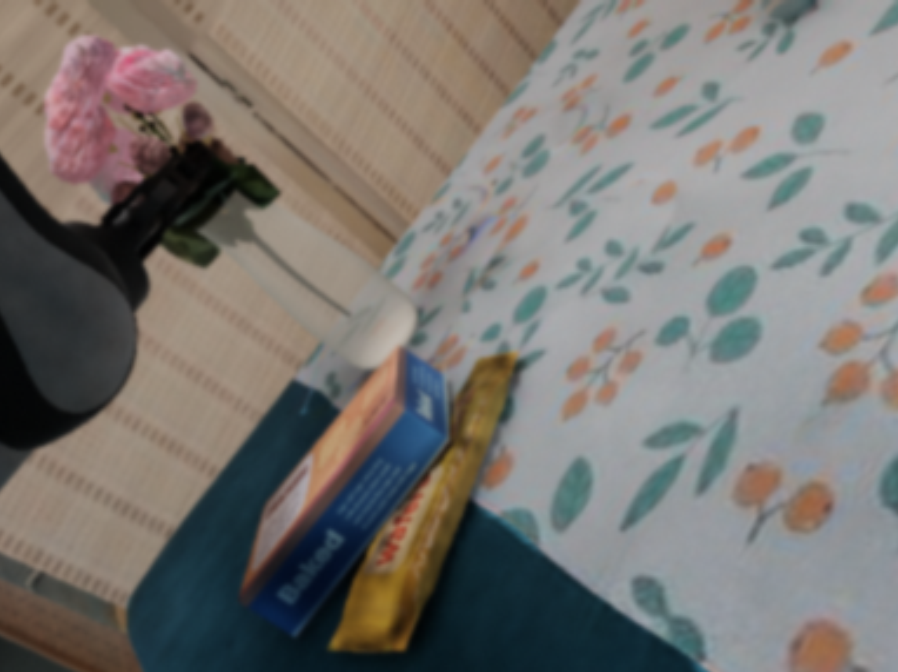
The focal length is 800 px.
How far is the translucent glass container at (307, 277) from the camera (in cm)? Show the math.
True span ≈ 7.2 cm
Endpoints: (282, 307), (337, 242)
Span in pixels = √((337 - 282)² + (307 - 242)²) = 85 px
Distance from the camera = focal length × true span / span in pixels = 800 × 7.2 / 85 = 67.8 cm
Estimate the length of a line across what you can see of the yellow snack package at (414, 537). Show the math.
True span ≈ 21.5 cm
Endpoints: (363, 650), (500, 352)
Span in pixels = √((500 - 363)² + (650 - 352)²) = 328 px
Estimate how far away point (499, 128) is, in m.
0.896
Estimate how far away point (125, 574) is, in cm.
103.9
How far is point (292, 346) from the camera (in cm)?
107.6
